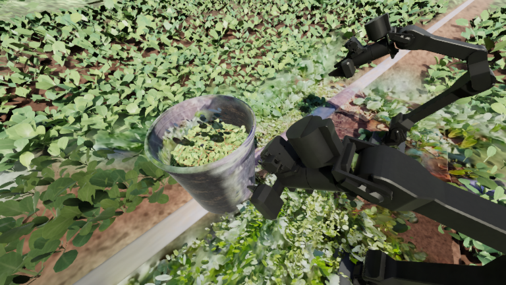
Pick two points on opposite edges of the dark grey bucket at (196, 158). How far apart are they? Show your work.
True size ≈ 32.9 cm
Opposite edges: (180, 184), (249, 106)
Size in the image = √((249 − 180)² + (184 − 106)²) = 104 px
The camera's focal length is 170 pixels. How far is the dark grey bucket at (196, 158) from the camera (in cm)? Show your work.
Depth = focal length × true size / size in the image = 170 × 32.9 / 104 = 53.8 cm
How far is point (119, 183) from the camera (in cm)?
78.4
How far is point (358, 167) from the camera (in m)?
0.241
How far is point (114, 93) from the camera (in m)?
1.240
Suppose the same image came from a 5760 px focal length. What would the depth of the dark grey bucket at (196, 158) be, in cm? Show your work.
Depth = focal length × true size / size in the image = 5760 × 32.9 / 104 = 1822.2 cm
